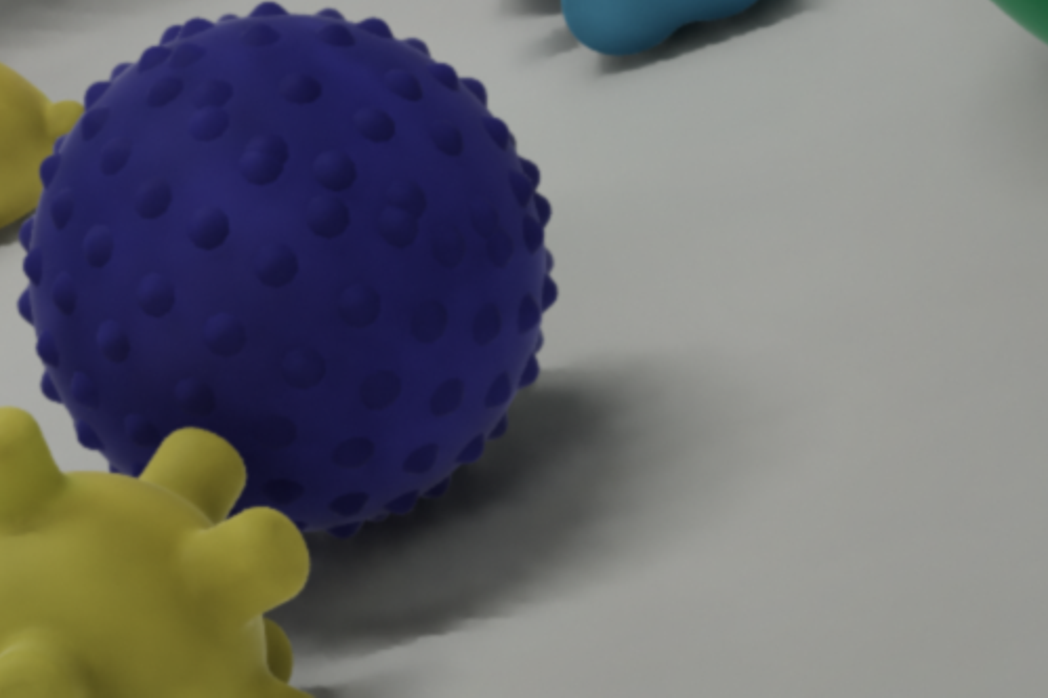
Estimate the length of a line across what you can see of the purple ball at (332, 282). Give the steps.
Actual size ≈ 8.4 cm
Endpoints: (42, 160), (539, 369)
Size in the image = √((539 - 42)² + (369 - 160)²) = 539 px
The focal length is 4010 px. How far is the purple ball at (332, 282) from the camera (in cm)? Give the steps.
Depth = focal length · actual size / size in the image = 4010 · 8.4 / 539 = 62.5 cm
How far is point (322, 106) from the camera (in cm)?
60.6
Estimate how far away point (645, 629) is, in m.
0.578
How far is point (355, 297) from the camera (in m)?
0.595
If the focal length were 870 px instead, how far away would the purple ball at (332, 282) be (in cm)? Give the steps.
Depth = focal length · actual size / size in the image = 870 · 8.4 / 539 = 13.6 cm
